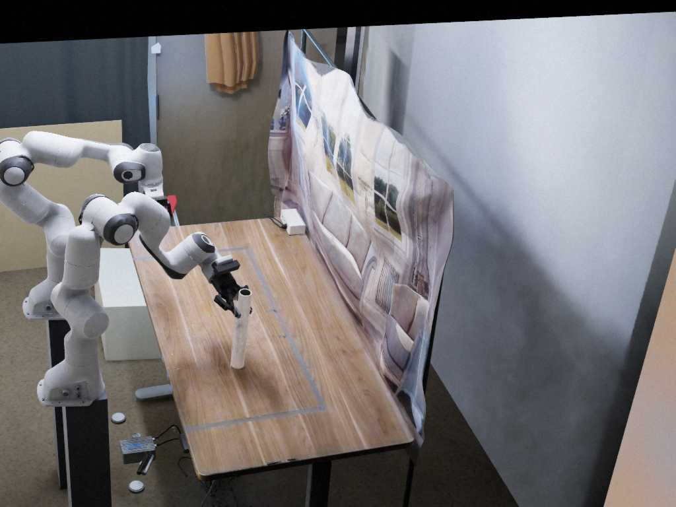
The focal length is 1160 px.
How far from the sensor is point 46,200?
4.082 m

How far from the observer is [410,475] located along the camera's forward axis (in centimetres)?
420.3

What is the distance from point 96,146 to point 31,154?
0.265 metres

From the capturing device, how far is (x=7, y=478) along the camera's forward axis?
4.773 m

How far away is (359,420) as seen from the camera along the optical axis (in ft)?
12.877

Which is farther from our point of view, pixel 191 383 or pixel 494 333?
pixel 494 333

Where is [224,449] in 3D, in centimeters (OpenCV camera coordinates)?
(-36.7, 63.5, 375.4)

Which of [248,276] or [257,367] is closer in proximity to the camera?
[257,367]

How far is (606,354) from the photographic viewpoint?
4.054 m

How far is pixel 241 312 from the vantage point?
3.928 metres

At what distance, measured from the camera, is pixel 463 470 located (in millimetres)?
5024

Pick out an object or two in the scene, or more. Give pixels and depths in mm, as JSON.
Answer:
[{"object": "white power socket box", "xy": [286, 216], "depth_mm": 4921}]

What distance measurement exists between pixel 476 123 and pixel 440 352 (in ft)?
3.971

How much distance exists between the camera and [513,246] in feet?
15.267

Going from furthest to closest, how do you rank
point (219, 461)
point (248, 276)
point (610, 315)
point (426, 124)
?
point (426, 124) > point (248, 276) > point (610, 315) > point (219, 461)

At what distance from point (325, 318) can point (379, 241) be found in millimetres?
468

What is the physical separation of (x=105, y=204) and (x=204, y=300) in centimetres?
89.5

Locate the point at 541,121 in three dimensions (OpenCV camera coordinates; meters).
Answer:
(0.760, -0.491, 4.317)
